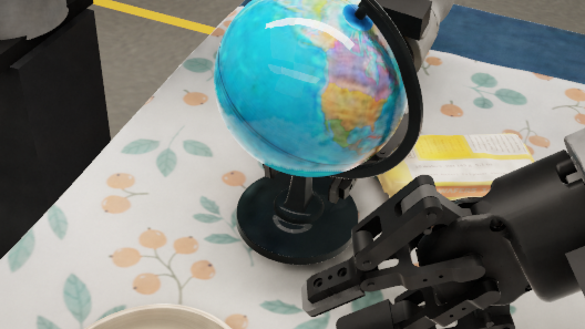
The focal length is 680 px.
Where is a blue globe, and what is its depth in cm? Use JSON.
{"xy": [297, 72], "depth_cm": 42.3}
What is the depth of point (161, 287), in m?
0.515
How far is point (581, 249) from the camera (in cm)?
31.2
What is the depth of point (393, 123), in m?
0.468
